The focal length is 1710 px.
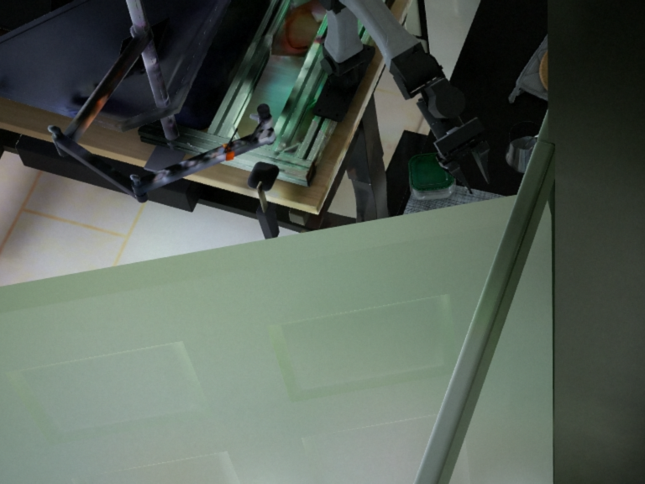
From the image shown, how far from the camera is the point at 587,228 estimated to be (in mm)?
1981

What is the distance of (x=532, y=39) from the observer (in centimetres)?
364.4

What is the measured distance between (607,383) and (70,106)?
158.7cm

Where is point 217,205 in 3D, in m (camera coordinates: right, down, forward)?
(-0.262, -0.091, 4.283)

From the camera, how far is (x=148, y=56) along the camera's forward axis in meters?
3.35

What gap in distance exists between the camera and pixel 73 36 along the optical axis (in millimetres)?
3620

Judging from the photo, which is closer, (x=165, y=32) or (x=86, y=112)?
(x=86, y=112)

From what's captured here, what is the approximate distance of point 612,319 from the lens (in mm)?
2145

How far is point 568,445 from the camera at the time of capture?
8.268 feet

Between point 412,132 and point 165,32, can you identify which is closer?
point 165,32

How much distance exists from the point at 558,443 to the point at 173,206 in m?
1.93

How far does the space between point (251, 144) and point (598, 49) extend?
1440 mm

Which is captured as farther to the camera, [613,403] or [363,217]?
[363,217]

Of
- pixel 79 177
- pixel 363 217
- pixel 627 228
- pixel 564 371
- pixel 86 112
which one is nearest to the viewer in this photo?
pixel 627 228

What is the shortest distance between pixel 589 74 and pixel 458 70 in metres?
1.91

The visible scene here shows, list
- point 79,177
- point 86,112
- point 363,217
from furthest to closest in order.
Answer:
point 79,177
point 363,217
point 86,112

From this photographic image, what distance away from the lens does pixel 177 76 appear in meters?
3.53

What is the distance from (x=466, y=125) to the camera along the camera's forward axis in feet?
10.08

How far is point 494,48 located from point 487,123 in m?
0.20

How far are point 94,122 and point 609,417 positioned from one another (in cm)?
149.6

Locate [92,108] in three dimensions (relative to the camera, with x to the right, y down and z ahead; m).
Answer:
(-0.431, -0.250, 3.217)

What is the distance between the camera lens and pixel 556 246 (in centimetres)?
204.0

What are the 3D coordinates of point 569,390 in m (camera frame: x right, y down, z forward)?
(0.343, 0.205, 2.360)
